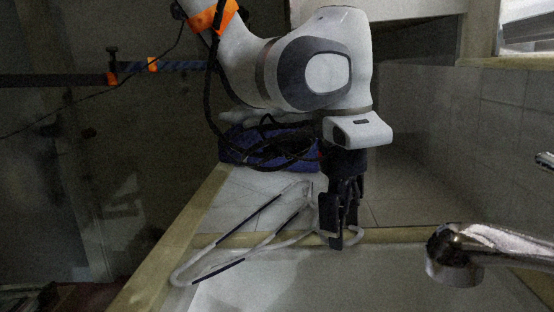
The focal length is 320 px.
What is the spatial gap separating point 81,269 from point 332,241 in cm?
200.6

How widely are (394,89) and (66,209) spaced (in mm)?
1850

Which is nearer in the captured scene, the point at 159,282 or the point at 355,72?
the point at 355,72

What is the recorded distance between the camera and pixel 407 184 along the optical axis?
0.726m

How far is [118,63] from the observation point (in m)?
0.744

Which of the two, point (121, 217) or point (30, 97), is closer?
point (30, 97)

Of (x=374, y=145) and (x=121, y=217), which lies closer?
(x=374, y=145)

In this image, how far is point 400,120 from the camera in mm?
993

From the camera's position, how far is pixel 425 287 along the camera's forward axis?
1.784 feet

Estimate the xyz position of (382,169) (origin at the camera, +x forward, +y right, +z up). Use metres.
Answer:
(0.832, 0.274, -0.035)

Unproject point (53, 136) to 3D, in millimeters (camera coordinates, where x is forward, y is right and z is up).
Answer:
(1690, -1180, 101)

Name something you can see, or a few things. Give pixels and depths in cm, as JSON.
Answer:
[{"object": "white hanger", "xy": [202, 276], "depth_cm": 45.4}, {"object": "tap spout", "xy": [452, 245], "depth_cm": 15.6}]

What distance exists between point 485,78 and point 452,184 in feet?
0.767

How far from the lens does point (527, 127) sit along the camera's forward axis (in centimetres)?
43.6

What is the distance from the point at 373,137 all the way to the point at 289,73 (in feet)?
0.440

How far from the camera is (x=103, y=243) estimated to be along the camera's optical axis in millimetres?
1875

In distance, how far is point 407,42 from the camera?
2.934 ft

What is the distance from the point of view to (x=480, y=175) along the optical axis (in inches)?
22.08
